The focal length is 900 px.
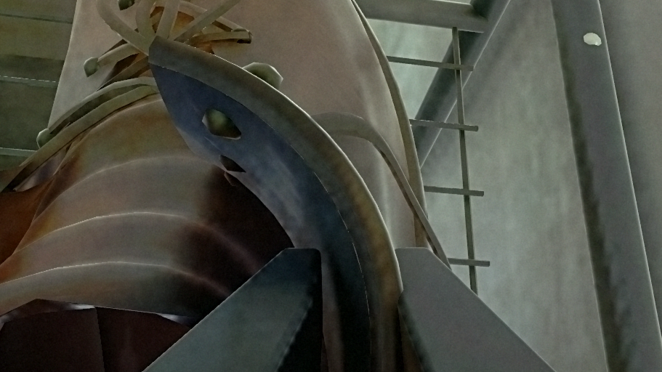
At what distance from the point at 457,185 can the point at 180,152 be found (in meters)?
0.266

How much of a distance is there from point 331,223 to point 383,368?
19mm

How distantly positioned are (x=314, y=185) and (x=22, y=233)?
98mm

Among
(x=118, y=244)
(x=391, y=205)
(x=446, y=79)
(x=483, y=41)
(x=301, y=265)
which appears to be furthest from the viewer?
(x=446, y=79)

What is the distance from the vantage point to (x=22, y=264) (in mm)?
131

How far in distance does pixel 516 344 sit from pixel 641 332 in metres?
0.156

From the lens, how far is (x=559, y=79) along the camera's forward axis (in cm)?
31.2

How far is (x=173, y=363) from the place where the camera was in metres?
0.074

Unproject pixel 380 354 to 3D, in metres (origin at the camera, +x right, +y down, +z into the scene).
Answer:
(0.005, 0.016, 0.085)

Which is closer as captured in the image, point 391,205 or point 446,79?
point 391,205

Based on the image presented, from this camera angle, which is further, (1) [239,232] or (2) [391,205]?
(2) [391,205]

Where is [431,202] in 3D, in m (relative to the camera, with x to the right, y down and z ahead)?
(0.053, 0.009, 0.467)

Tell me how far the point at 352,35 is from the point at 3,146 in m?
0.625

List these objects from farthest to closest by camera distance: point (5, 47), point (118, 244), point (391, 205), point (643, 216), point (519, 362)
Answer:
1. point (5, 47)
2. point (643, 216)
3. point (391, 205)
4. point (118, 244)
5. point (519, 362)

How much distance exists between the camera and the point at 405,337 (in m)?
0.083

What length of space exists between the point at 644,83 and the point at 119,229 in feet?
0.564

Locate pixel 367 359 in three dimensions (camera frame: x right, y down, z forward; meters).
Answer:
(0.004, 0.017, 0.087)

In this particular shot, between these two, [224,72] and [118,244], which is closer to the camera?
[224,72]

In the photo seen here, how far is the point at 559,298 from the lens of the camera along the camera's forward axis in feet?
0.971

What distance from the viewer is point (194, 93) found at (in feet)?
0.336

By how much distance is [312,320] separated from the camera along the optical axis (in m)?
0.090

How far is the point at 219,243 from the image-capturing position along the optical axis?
13.3 cm

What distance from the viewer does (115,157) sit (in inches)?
6.99
